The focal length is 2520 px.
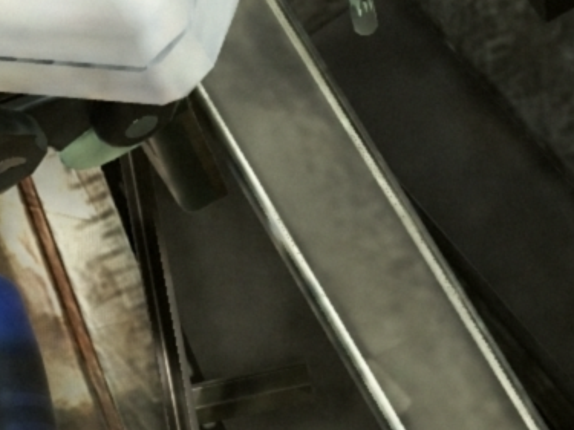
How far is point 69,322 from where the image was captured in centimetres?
39.6

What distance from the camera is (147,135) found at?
33.6cm

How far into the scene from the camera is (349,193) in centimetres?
34.9

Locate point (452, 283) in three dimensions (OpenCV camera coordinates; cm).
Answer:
(2.3, 0.9, 34.3)

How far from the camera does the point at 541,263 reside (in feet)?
3.836

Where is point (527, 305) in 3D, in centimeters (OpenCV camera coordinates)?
(11.1, 4.2, 116.1)

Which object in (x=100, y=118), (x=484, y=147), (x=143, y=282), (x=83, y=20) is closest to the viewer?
(x=83, y=20)

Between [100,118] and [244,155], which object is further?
[244,155]

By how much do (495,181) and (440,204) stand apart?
0.093 ft

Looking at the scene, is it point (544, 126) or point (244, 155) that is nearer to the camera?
point (244, 155)

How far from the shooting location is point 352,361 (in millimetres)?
340

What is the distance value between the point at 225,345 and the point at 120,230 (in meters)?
0.025

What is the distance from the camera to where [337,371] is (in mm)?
401

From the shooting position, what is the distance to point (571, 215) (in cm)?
117.8

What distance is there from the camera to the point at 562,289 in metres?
1.163

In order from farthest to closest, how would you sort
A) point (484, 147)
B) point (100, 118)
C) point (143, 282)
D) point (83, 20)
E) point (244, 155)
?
point (484, 147) > point (143, 282) > point (244, 155) > point (100, 118) > point (83, 20)

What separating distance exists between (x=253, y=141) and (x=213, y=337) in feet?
0.199

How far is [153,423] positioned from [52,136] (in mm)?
69

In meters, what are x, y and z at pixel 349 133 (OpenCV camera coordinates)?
(0.009, -0.011, 0.353)

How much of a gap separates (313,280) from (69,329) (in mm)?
64

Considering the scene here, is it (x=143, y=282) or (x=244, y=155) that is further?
(x=143, y=282)

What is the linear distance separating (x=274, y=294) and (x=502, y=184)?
2.583ft

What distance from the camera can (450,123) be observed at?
1203 millimetres
